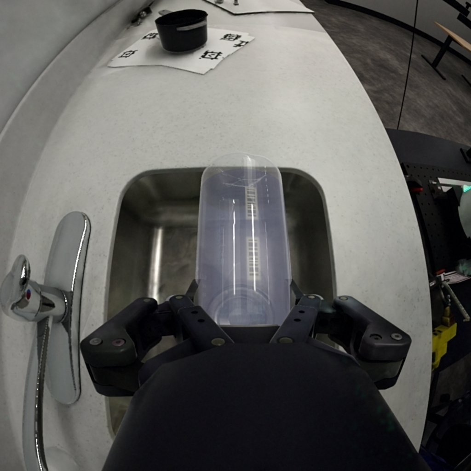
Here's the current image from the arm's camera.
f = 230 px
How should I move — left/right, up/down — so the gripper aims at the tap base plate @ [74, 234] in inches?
Approximately 8.3 inches to the left and 1.4 inches up.
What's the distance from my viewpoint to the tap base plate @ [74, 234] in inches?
Maybe 9.8 inches.
